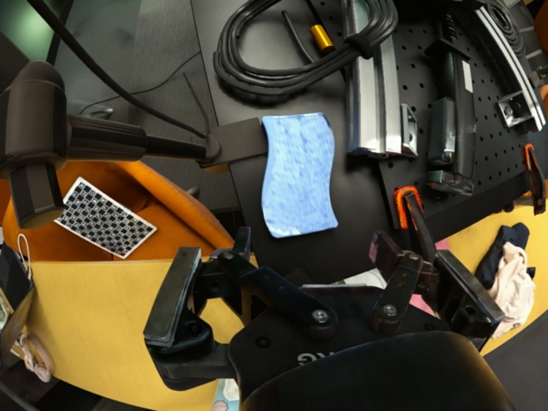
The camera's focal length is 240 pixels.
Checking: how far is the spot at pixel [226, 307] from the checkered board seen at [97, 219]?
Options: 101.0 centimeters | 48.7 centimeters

48.7 centimeters

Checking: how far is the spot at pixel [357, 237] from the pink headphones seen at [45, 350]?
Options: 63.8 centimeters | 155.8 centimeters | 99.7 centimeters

99.7 centimeters

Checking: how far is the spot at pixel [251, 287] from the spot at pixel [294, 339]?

2.8 centimeters

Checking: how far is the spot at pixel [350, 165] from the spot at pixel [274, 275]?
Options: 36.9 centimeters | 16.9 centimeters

16.9 centimeters

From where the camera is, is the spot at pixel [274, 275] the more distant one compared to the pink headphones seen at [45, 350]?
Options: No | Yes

No

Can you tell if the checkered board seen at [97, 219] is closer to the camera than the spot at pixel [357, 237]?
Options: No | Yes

No

